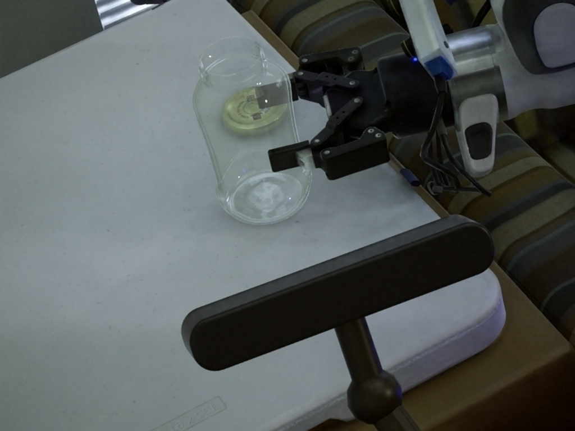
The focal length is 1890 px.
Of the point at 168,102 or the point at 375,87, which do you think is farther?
the point at 168,102

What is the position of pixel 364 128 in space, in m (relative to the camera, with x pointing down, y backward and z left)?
(-0.077, -1.665, -0.068)

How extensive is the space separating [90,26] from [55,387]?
3.085 feet

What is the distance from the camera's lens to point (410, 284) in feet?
3.35

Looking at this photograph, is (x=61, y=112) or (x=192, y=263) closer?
(x=192, y=263)

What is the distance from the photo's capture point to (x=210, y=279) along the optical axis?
5.558ft

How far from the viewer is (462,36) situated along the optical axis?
1673 mm

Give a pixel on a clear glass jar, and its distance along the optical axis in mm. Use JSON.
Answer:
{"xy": [260, 97], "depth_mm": 1640}

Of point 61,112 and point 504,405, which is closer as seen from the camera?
point 504,405

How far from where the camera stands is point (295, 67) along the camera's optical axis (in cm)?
195.1

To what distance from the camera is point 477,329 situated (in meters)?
1.60

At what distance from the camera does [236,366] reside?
1.61 m

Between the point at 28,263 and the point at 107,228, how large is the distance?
80 millimetres

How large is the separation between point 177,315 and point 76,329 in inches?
3.59

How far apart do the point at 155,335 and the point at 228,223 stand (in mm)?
147

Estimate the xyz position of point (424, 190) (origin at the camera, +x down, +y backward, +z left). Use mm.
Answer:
(-24, -1783, -130)

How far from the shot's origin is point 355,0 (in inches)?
80.39

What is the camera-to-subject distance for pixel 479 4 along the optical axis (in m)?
2.02
